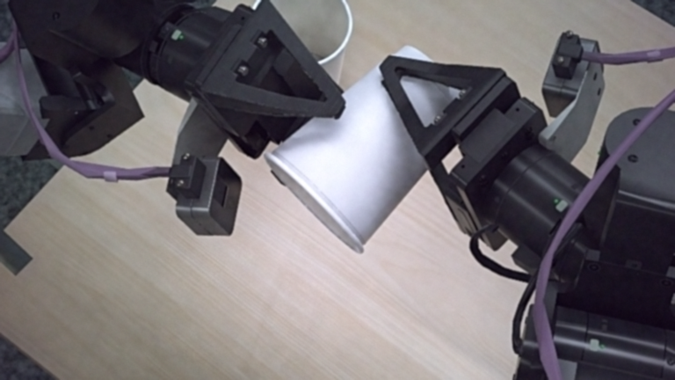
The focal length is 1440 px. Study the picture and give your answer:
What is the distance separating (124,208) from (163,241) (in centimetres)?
4.9

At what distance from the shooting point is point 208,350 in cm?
122.7

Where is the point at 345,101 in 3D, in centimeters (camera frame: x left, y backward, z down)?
(-0.5, -83.9, -5.1)

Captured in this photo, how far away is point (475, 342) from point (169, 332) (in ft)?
0.857

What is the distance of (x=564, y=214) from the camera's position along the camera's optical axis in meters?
0.804

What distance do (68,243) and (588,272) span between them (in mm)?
631

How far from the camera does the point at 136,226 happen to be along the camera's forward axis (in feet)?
4.185

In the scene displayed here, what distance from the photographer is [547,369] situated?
72.5cm

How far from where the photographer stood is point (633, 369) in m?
0.735

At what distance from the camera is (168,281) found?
125.3 centimetres

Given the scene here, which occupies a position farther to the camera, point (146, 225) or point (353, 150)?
point (146, 225)

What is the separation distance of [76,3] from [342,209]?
204 millimetres

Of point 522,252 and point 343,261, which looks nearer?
point 522,252

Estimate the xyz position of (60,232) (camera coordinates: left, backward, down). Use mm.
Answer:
(245, -1274, 38)

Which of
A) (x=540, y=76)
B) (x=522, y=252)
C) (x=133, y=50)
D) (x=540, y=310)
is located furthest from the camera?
(x=540, y=76)

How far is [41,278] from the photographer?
49.47 inches

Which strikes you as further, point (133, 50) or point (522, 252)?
point (133, 50)

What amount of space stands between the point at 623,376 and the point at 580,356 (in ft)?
0.078

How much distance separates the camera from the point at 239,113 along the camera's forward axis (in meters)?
0.894

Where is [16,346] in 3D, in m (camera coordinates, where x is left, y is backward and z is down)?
(0.275, -1.236, 0.134)

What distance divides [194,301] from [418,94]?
0.451 meters

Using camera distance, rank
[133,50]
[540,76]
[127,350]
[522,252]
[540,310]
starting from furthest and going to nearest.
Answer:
[540,76], [127,350], [133,50], [522,252], [540,310]

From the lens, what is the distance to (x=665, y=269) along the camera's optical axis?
74.2 cm
